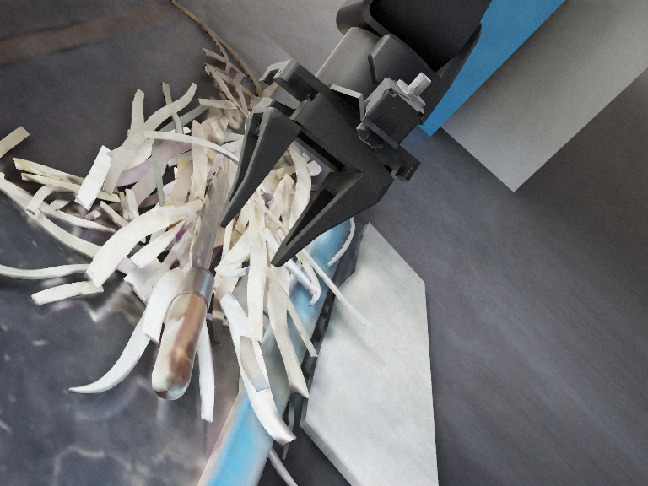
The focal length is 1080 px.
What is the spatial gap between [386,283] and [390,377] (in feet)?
0.425

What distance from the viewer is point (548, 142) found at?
1.355m

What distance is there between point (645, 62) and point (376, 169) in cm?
76.1

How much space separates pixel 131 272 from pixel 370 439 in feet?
0.668

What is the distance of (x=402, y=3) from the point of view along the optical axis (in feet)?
2.107

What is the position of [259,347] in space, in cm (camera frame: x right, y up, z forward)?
(-4.2, -6.8, 70.5)

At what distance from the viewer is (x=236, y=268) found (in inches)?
30.85

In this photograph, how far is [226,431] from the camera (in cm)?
63.9

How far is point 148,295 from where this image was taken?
68.2 cm

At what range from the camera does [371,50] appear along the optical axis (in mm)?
642

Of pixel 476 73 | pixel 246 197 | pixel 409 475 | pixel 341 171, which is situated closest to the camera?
pixel 246 197

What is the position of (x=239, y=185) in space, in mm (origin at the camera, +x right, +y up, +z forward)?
(-52, 35, 660)

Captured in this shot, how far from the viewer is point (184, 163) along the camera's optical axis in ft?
2.738

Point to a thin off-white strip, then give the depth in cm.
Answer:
[310, 348], 73.6 cm

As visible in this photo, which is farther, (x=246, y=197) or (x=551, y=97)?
(x=551, y=97)

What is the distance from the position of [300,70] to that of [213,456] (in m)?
0.229

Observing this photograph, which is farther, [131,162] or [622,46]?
[622,46]

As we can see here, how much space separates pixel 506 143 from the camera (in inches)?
53.74
